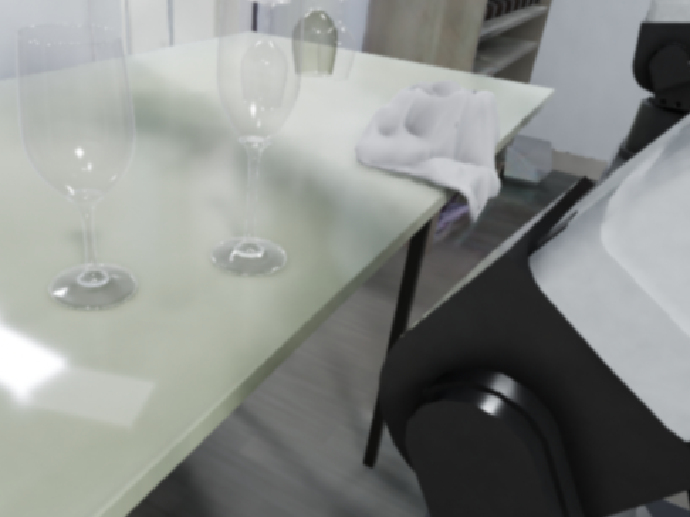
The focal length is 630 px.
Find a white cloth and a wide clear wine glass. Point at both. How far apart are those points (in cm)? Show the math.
White cloth: pixel (420, 129), depth ≈ 63.4 cm
Wide clear wine glass: pixel (97, 152), depth ≈ 33.2 cm
Difference across the image ≈ 26.0 cm
Depth difference = 63.4 - 33.2 = 30.2 cm
Total distance = sqrt(difference across the image^2 + depth difference^2) = sqrt(26.0^2 + 30.2^2) = 39.9 cm
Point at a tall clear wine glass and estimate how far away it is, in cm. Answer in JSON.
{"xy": [256, 117], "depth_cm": 38.0}
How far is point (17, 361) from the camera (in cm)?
34.0
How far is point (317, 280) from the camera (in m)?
0.44
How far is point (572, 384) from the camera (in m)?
0.14
